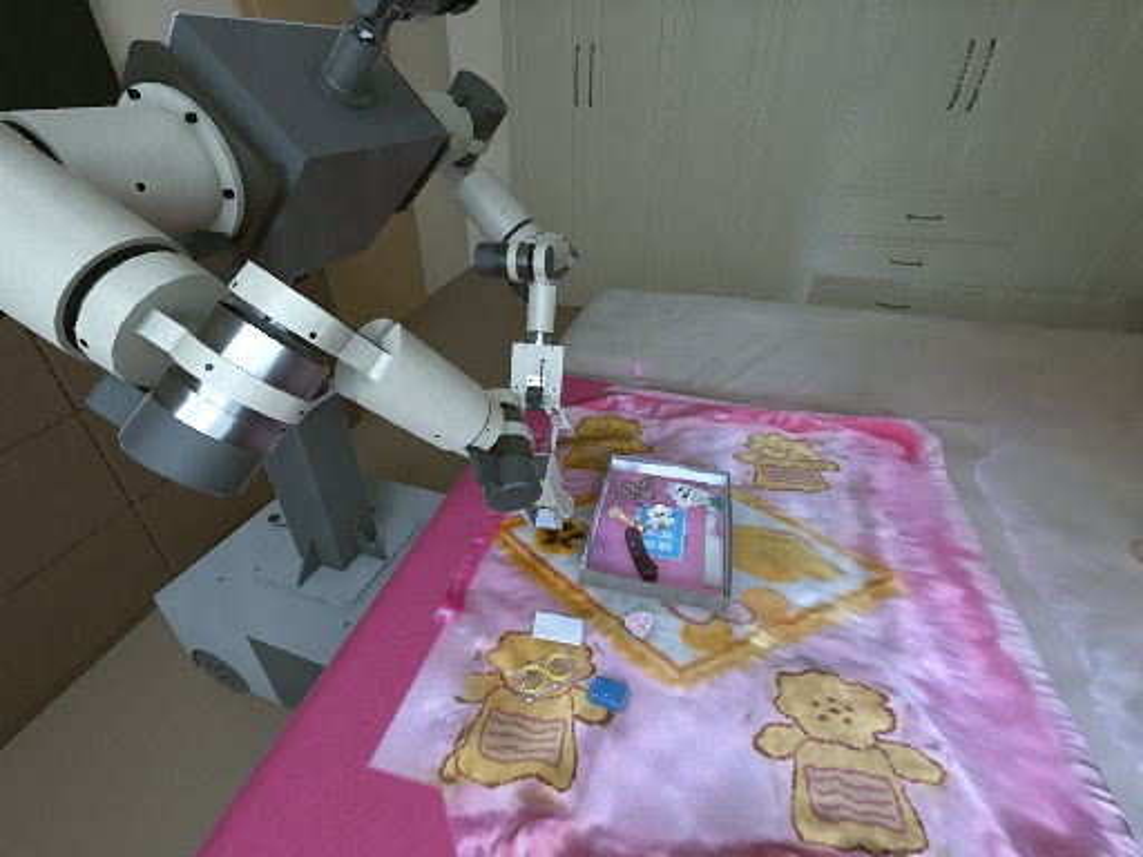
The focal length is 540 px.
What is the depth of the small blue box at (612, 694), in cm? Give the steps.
Actual size ≈ 5.7 cm
Edge pixels: (587, 686), (629, 701)
Size in the image = √((629 - 587)² + (701 - 686)²) = 45 px
Depth = focal length × actual size / size in the image = 540 × 5.7 / 45 = 68.4 cm
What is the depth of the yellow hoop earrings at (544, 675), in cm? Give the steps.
Actual size ≈ 8.8 cm
Edge pixels: (516, 688), (575, 661)
Size in the image = √((575 - 516)² + (688 - 661)²) = 65 px
Depth = focal length × actual size / size in the image = 540 × 8.8 / 65 = 73.1 cm
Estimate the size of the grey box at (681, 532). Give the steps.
Actual size ≈ 24.9 cm
Edge pixels: (592, 515), (731, 543)
Size in the image = √((731 - 592)² + (543 - 515)²) = 142 px
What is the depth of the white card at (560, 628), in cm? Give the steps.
Actual size ≈ 8.6 cm
Edge pixels: (529, 623), (587, 634)
Size in the image = √((587 - 529)² + (634 - 623)²) = 59 px
Depth = focal length × actual size / size in the image = 540 × 8.6 / 59 = 78.7 cm
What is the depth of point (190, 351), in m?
0.32
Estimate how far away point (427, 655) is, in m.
0.77
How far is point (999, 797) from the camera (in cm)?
61.9
